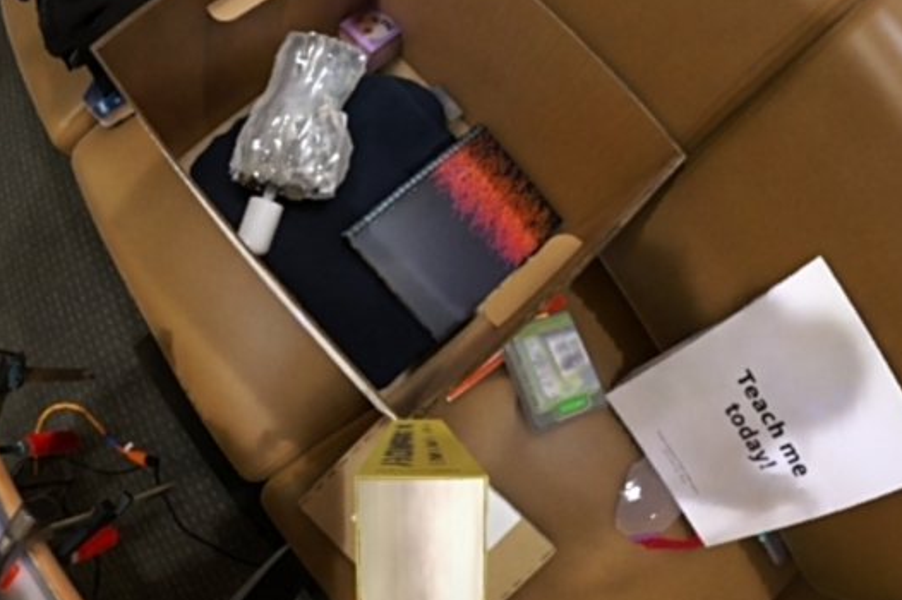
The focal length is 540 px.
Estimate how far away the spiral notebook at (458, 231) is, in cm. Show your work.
Actual size ≈ 15.5 cm
Opposite edges: (409, 176), (502, 281)
Size in pixels = √((502 − 409)² + (281 − 176)²) = 140 px
Depth = focal length × actual size ÷ size in pixels = 540 × 15.5 ÷ 140 = 59.8 cm
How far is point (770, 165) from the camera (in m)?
0.35
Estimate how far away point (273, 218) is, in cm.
52.7
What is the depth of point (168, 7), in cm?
36.6
